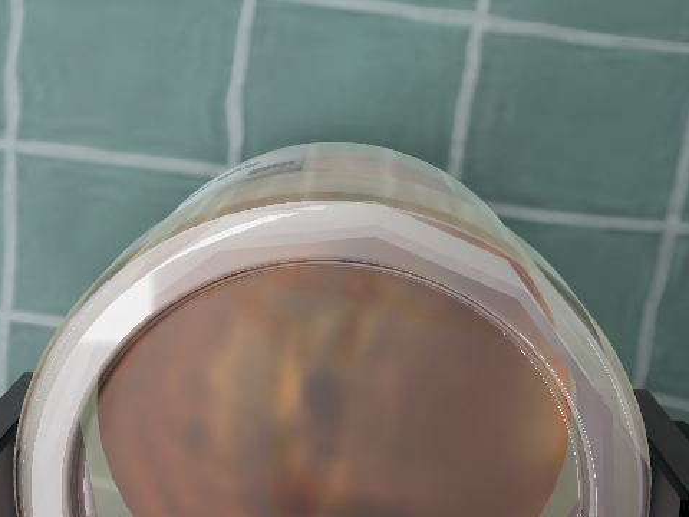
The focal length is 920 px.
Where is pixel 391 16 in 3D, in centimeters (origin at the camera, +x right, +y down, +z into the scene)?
(1.0, -5.0, 19.1)

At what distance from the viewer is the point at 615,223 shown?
0.202m

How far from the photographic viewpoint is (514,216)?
20.2 centimetres

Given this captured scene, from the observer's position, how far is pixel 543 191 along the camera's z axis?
0.200m

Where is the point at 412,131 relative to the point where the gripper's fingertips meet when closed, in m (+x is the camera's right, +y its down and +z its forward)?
(0.017, -0.054, 0.041)

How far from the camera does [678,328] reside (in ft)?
0.680

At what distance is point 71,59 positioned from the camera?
0.191m

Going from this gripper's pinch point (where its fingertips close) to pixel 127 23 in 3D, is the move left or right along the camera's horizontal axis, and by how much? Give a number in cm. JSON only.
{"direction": "left", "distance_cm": 4.3}

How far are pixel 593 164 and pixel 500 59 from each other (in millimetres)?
30

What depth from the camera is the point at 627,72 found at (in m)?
0.194

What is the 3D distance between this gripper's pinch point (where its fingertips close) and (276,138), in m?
0.068

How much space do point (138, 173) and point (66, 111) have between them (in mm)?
20

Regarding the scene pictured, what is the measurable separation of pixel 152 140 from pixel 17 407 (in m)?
0.080

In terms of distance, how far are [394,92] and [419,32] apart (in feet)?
0.044

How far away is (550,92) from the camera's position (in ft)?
0.639

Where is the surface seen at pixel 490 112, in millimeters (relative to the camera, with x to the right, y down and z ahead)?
(31, -31, 196)

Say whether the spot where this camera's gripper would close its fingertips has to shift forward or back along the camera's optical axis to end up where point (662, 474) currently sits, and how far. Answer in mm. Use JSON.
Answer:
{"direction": "back", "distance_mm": 38}

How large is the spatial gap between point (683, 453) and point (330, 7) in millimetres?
112

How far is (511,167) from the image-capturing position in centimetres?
19.9

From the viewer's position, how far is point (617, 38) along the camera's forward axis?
0.192 metres

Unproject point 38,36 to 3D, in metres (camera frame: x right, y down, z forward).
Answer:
(-0.064, -0.046, 0.190)
